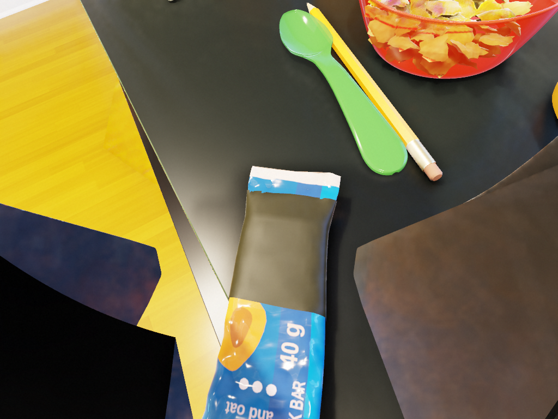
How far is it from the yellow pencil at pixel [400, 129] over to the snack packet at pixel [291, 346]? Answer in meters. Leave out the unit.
0.128
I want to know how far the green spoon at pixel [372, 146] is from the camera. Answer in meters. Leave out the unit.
0.181
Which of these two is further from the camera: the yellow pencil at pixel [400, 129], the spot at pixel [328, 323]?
yellow pencil at pixel [400, 129]
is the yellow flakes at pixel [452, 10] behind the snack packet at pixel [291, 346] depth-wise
yep
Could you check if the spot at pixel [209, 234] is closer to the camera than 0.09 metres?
nope
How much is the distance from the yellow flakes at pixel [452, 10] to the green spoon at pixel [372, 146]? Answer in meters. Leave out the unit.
0.104
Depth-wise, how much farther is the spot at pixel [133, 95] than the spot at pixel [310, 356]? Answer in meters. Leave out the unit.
0.116
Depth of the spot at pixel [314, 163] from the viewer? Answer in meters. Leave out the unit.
0.188
